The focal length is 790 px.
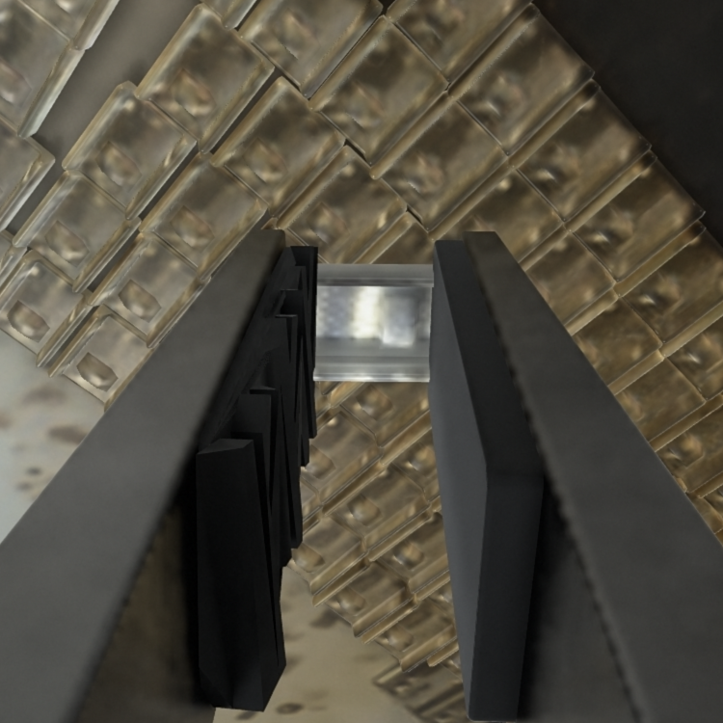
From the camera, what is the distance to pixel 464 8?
0.348ft

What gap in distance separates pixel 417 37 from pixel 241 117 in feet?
0.092

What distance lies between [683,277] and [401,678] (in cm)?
10.2

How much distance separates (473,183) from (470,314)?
0.183 ft

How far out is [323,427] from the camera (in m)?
0.138

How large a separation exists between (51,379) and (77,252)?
0.027m

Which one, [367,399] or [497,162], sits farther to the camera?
[367,399]

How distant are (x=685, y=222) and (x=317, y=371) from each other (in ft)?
0.205

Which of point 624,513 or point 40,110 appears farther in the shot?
point 40,110

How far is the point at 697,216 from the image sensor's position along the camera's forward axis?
0.376 feet

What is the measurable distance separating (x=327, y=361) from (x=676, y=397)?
7.0cm

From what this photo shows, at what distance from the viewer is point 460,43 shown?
108 mm

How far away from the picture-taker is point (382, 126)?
114 millimetres

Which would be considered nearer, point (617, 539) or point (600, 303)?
point (617, 539)

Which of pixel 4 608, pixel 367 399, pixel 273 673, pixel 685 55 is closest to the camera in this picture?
pixel 4 608

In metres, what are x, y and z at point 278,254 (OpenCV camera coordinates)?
(-0.009, -0.011, 0.080)

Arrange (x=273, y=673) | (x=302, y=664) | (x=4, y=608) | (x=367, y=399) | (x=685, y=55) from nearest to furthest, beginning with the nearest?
(x=4, y=608) < (x=273, y=673) < (x=685, y=55) < (x=367, y=399) < (x=302, y=664)

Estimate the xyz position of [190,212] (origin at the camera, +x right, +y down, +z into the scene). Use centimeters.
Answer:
(-2.6, -2.3, 12.1)

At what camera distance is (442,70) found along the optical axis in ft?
0.359

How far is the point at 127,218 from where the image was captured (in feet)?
0.392

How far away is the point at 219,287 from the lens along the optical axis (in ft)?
0.222

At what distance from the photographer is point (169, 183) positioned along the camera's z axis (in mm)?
121

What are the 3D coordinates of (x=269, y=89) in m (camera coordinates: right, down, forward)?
(-0.013, -0.038, 0.110)
